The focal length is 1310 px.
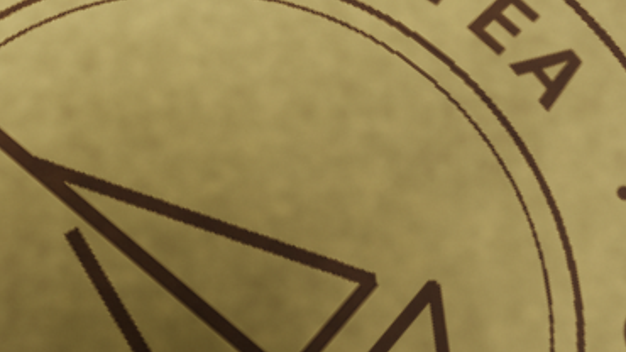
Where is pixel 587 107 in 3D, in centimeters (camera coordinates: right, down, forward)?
(2.3, -0.6, 11.0)

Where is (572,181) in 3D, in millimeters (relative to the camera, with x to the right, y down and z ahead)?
(21, 0, 108)

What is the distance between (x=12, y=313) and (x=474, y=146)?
0.04 meters

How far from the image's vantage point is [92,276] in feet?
0.33

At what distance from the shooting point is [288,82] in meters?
0.11

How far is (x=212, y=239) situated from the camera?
103 millimetres

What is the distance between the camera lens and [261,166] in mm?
106

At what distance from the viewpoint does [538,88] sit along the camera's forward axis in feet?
0.36

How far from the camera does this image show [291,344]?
0.332 ft

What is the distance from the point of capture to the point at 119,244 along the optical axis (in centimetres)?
10.3

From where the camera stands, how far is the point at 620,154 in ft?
0.36

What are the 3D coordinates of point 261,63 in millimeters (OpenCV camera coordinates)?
(-4, -9, 109)

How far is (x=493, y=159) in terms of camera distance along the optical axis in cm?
10.8
